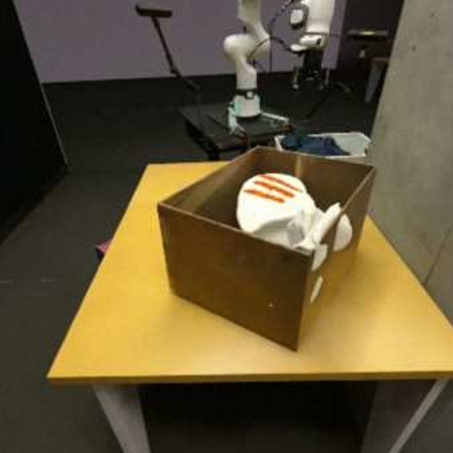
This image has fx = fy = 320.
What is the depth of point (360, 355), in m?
0.70
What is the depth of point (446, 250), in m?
0.76
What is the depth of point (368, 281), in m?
0.89
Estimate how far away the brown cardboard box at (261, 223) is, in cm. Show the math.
Physical span ≈ 47.4 cm
Edge pixels: (184, 186), (348, 264)
Apparent span = √((348 − 184)² + (264 − 186)²) = 182 px
Depth = focal length × physical span ÷ apparent span = 320 × 47.4 ÷ 182 = 83.3 cm
